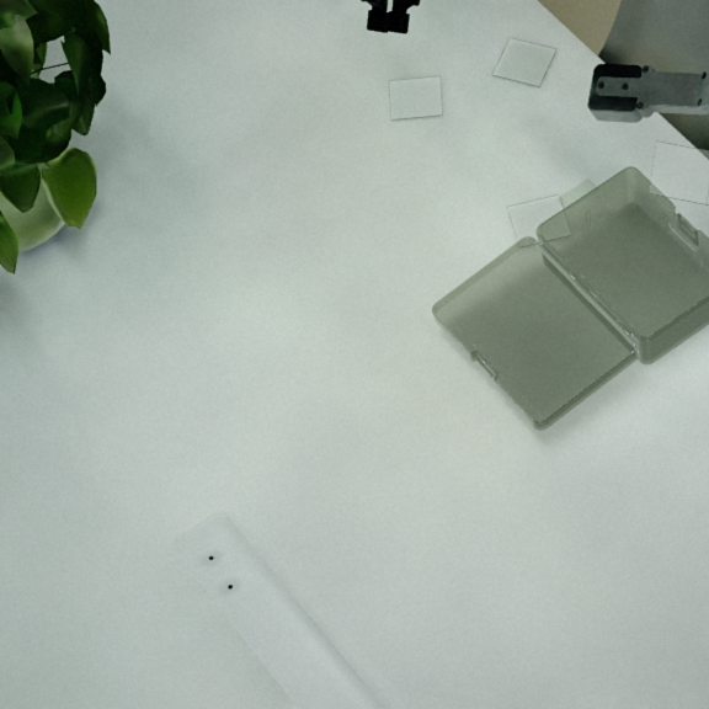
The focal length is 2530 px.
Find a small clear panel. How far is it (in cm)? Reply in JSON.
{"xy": [406, 96], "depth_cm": 239.9}
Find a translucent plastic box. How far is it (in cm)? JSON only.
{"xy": [623, 282], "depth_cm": 226.0}
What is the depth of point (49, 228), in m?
2.33
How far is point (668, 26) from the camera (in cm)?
235.2
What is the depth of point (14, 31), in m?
2.14
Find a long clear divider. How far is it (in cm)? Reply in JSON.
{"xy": [678, 182], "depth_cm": 217.5}
